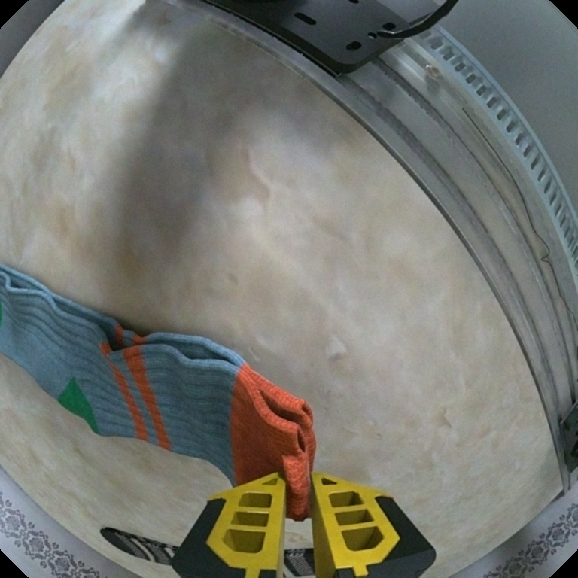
How far from the camera would you say the striped sock located at 120,541 is? Round it. Write numbers in words.
Twenty centimetres
what depth is the spot at 47,303 at
Round it. Write numbers in words.
Thirteen centimetres
Which of these two is further from the camera: the blue sock located at 56,350, the spot at 513,296?
The spot at 513,296
Estimate the camera's range to the spot at 332,345. Round it. Write numbers in words.
Fifteen centimetres
the depth at the spot at 60,273? Round it. Write numbers in words.
Fourteen centimetres
If I'm looking through this camera, how far away is the spot at 469,135? Round it. Write numbers in words.
Thirteen centimetres
Say the depth of the spot at 411,25. Round it. Write numbers in words.
Eleven centimetres
